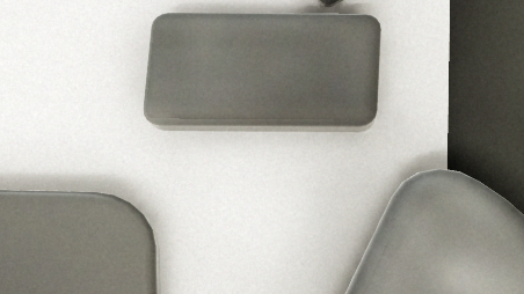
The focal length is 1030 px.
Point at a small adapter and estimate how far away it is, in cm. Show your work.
Location: (296, 63)
Opposite edges: (147, 71), (378, 73)
Size in pixels = √((378 − 147)² + (73 − 71)²) = 231 px
Actual size ≈ 4.4 cm
Depth = focal length × actual size ÷ size in pixels = 1030 × 4.4 ÷ 231 = 19.6 cm
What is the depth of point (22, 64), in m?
0.208
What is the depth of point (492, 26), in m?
0.213
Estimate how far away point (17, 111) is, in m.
0.207
